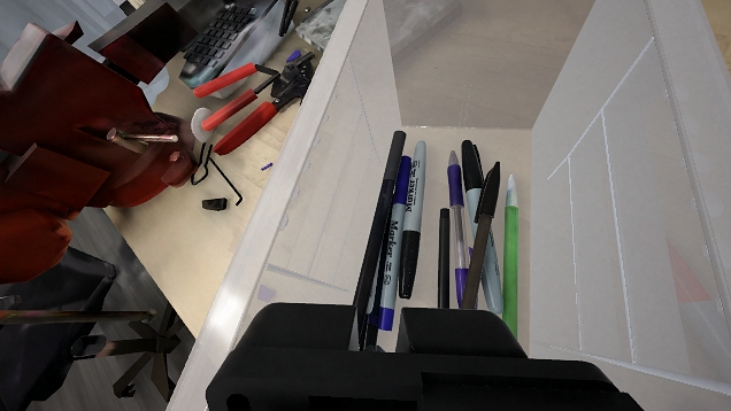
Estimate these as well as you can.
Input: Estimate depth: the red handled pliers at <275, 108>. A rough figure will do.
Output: That's 0.30 metres.
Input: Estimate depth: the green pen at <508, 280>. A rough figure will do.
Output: That's 0.16 metres.
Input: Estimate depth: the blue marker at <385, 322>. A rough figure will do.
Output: That's 0.16 metres.
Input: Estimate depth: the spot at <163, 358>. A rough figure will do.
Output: That's 1.06 metres.
